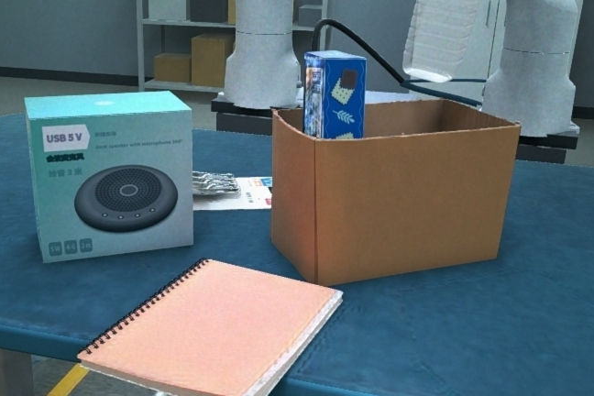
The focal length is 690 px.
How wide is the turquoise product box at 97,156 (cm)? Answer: 16.2 cm
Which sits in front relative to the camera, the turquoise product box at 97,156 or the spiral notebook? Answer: the spiral notebook
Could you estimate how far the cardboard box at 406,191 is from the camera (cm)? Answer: 67.3 cm
